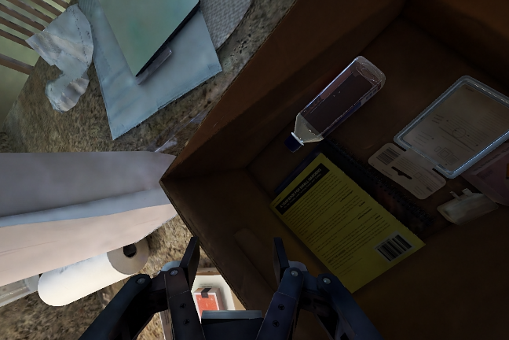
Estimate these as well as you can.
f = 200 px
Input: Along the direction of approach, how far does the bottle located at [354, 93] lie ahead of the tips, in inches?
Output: Around 7.0 in.
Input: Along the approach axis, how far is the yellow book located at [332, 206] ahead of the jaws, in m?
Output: Around 0.165 m.
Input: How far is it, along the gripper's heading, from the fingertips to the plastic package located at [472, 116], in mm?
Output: Around 141 mm.
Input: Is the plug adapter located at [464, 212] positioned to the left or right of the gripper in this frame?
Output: Right.
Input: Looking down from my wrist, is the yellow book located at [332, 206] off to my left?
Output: No.
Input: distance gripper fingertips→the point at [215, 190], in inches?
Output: Around 5.2 in.
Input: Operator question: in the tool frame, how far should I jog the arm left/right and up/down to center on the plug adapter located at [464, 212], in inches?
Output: 12.4 in right, then 0.8 in down.
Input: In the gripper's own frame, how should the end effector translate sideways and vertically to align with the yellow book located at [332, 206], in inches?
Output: 6.4 in right, then 1.7 in down.
